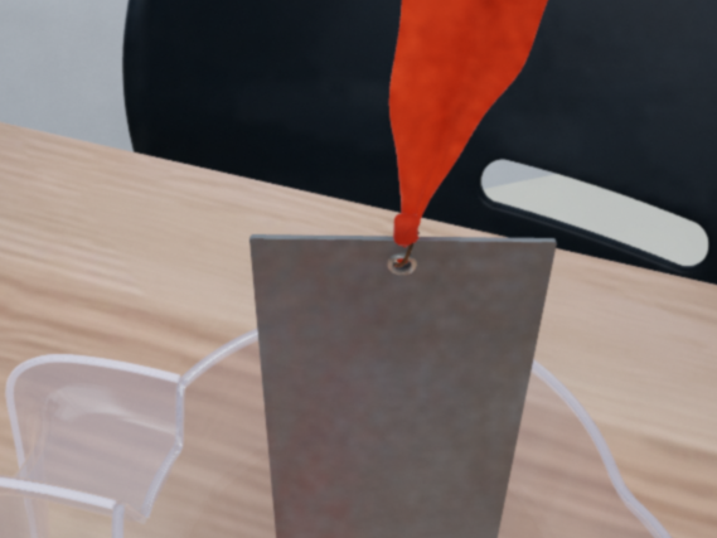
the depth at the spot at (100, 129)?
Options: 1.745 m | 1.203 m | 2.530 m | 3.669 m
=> 1.203 m
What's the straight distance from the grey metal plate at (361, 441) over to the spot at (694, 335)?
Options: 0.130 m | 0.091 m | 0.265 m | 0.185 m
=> 0.185 m
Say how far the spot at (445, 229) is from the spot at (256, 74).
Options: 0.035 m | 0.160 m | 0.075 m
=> 0.160 m
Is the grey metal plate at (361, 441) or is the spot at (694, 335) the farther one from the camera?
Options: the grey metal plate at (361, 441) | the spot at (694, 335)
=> the spot at (694, 335)
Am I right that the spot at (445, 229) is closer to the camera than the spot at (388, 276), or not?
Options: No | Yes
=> No
